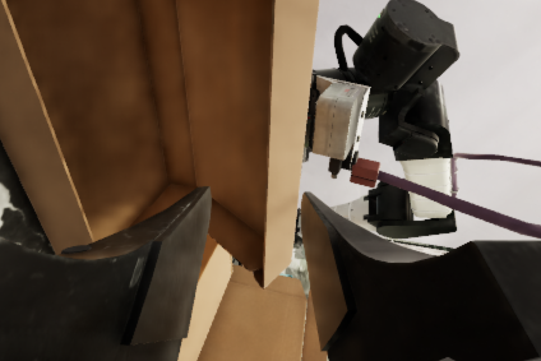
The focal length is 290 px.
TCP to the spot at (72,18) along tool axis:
9.2 centimeters
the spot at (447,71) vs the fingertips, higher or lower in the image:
Higher
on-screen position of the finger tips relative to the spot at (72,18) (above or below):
Below
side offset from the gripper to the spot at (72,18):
Left: 10.7 centimeters
